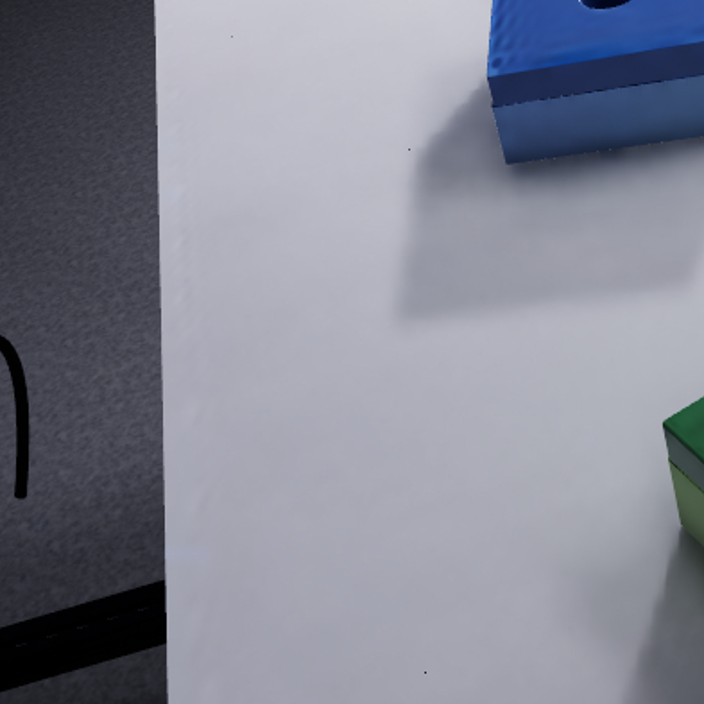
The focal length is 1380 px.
Measured from the camera, the farther of the point at (278, 188) and the point at (269, 572) is the point at (278, 188).
The z-distance from the camera to the point at (665, 68) is 14.2 inches.
The point at (278, 188) and the point at (201, 559) are 5.4 inches apart.
The distance separating the point at (665, 68) and the point at (223, 409) is roughly 5.8 inches.
From the camera, the point at (334, 145) is more distant than the point at (325, 416) by 3.4 inches.
In camera coordinates, the point at (201, 559) has a depth of 12.3 inches.
The depth of the point at (223, 409) is 13.7 inches.
